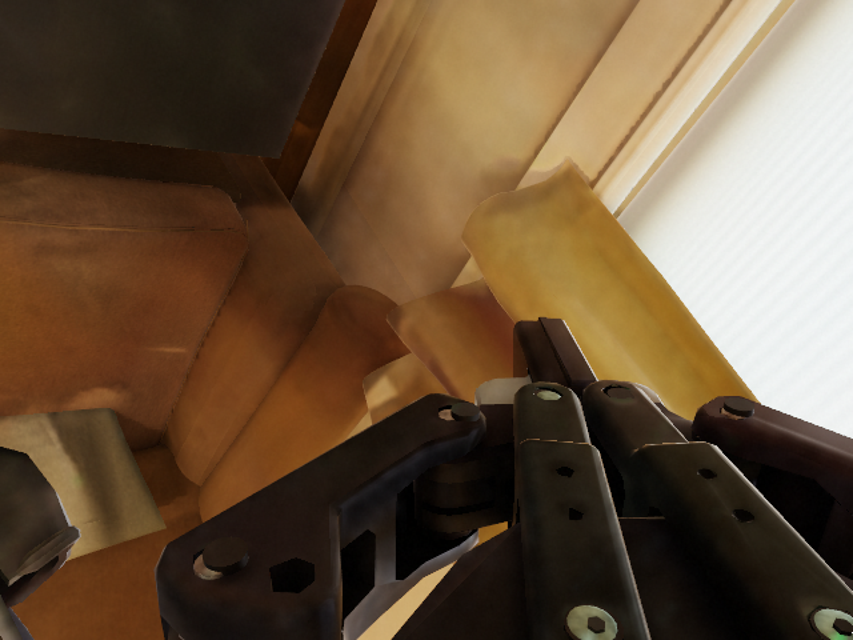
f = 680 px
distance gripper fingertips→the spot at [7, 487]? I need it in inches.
~13.2 inches
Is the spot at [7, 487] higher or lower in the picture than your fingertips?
lower
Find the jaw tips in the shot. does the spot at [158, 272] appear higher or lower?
higher
